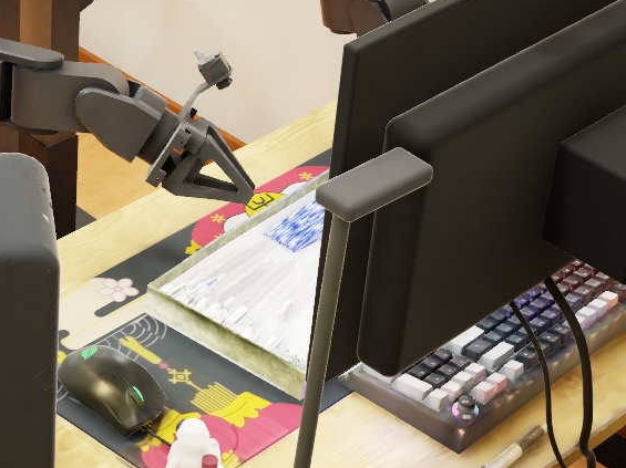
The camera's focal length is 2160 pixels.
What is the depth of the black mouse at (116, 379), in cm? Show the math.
Physical size ≈ 6.1 cm
Opposite edges: (92, 411), (132, 359)
Size in the image = √((132 - 92)² + (411 - 359)²) = 66 px
Depth = focal length · physical size / size in the image = 2160 · 6.1 / 66 = 199.6 cm
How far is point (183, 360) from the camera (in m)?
2.094
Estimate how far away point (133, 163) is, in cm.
381.4
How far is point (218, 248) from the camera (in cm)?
221.0
